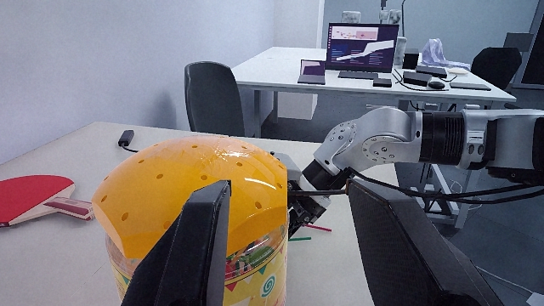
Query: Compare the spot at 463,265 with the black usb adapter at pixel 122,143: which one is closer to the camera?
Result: The spot at 463,265.
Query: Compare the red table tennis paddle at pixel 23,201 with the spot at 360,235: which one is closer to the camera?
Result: The spot at 360,235.
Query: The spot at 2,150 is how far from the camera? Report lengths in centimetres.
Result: Around 71.8 cm.
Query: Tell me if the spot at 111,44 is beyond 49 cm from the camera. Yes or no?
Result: Yes.
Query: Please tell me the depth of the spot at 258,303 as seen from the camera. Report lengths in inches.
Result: Around 9.6 in.
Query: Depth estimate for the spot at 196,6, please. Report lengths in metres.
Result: Around 1.557 m.
